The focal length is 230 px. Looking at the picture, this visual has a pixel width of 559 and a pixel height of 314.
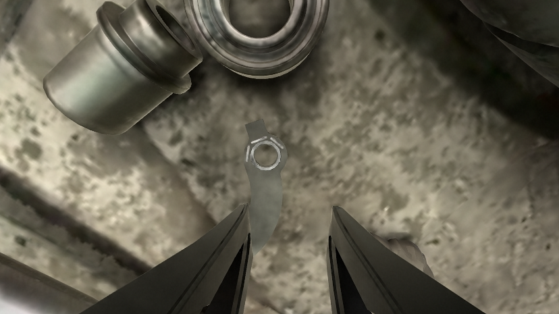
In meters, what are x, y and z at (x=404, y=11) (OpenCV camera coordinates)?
(0.054, -0.062, 0.097)

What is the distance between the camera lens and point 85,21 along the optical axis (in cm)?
9.7

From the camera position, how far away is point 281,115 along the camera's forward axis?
0.107m

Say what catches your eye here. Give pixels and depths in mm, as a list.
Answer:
- silver bearing [204, 19]: 85 mm
- silver spacer collar [141, 46]: 73 mm
- flat grey plate [269, 200]: 116 mm

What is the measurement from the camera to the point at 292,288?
0.131m

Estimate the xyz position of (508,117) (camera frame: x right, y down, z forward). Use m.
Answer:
(0.113, -0.019, 0.109)

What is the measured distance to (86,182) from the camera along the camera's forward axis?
4.49 inches

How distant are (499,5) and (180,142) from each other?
0.122m

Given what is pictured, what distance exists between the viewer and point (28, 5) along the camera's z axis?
0.315 feet

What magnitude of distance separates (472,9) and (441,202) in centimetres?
8.9

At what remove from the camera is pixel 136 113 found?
3.40 inches

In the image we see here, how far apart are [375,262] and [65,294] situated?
0.406 ft

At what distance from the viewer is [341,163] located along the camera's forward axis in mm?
113

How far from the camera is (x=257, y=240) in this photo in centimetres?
12.1

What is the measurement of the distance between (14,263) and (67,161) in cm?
4.4
